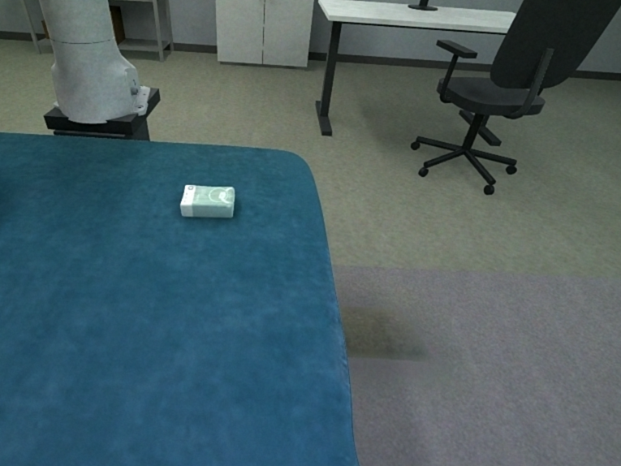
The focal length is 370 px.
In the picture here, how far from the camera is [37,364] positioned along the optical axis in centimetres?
33.3

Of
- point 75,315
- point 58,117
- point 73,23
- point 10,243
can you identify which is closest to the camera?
point 75,315

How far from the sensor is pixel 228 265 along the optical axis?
0.470m

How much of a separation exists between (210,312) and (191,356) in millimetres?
58

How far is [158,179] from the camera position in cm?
60.4

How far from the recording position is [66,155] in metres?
0.631

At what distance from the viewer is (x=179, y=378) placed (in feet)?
1.129

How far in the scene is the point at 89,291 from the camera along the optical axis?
408 millimetres

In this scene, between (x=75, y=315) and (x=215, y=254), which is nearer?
(x=75, y=315)

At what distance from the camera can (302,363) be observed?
376mm

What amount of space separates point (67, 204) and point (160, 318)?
0.272 m

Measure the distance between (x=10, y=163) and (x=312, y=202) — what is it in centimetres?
51.6

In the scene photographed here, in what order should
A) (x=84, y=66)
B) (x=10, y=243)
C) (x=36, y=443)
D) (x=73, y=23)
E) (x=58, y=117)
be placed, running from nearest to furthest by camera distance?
(x=36, y=443) → (x=10, y=243) → (x=73, y=23) → (x=84, y=66) → (x=58, y=117)

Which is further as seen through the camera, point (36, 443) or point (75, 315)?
point (75, 315)

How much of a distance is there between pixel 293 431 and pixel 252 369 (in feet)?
0.225

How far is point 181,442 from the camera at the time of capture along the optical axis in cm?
30.2

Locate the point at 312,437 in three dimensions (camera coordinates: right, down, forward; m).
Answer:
(0.000, 0.175, 0.322)

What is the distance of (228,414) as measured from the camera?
12.82 inches

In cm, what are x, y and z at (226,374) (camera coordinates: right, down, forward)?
(-8.3, 13.6, 35.4)

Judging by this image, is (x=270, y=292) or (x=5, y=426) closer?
(x=5, y=426)

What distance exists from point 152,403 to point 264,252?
0.230m

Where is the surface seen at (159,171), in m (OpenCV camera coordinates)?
(-0.262, -0.106, 0.624)

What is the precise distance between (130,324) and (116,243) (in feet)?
0.463
